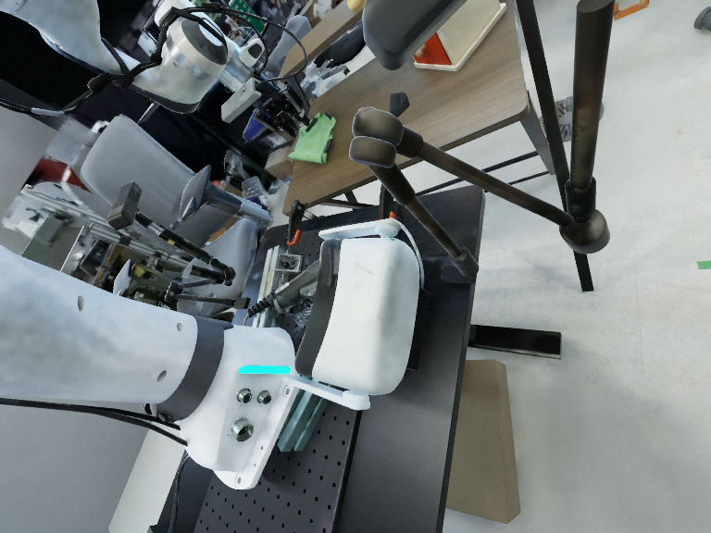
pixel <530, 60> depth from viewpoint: 67.1 cm
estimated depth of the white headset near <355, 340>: 29.8 cm
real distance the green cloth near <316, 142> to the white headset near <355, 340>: 71.9 cm
